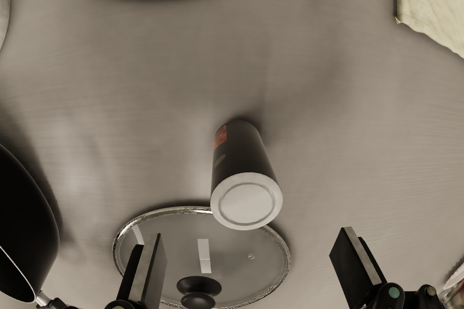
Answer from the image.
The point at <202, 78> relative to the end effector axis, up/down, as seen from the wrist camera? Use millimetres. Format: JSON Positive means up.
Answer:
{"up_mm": 60}
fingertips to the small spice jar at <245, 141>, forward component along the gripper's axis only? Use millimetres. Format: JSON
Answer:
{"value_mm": 55}
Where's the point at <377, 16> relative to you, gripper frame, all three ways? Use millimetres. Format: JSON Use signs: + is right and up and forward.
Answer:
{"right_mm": 124, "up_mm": 129, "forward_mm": 101}
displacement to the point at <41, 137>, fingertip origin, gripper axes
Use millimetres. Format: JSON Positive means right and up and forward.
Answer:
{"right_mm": -211, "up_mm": 12, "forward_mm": 103}
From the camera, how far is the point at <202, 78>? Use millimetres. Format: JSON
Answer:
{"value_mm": 181}
